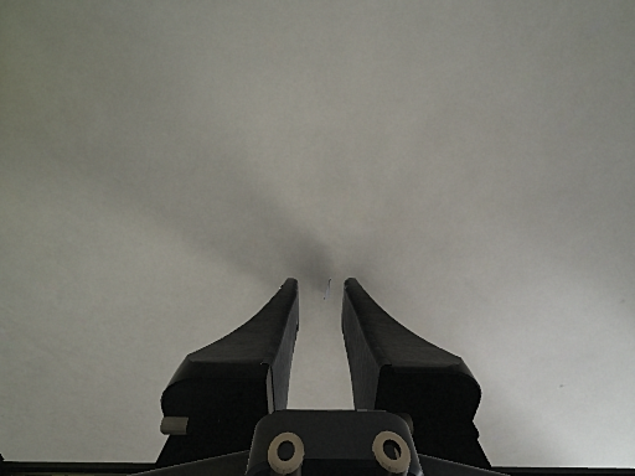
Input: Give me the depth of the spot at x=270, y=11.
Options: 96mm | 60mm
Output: 96mm
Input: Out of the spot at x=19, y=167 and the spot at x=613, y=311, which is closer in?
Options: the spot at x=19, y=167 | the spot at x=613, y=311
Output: the spot at x=19, y=167
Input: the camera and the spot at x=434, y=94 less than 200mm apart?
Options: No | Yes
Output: Yes
